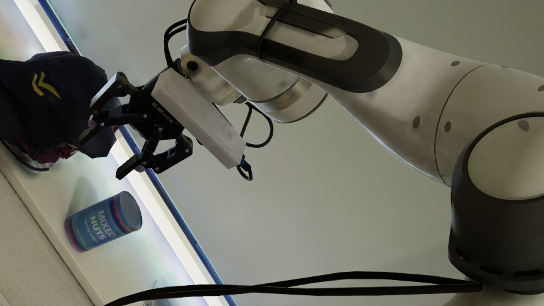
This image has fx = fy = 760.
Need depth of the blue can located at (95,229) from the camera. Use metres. 1.30 metres.
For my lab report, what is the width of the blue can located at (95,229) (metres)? 0.07 metres.
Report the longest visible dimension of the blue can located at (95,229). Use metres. 0.14 metres.
